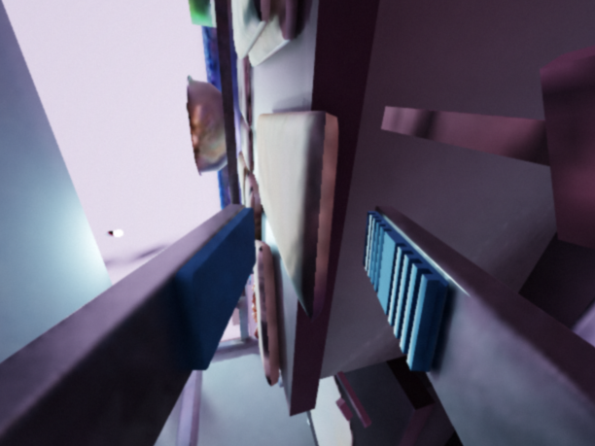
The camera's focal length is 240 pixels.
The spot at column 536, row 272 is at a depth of 304 millimeters.
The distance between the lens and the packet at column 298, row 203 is 107 millimeters.
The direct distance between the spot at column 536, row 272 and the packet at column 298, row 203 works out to 373 millimeters.
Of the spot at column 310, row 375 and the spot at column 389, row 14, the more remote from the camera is the spot at column 310, row 375.
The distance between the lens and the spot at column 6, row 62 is 1031 millimeters.
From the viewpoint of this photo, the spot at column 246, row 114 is 383 millimeters away.
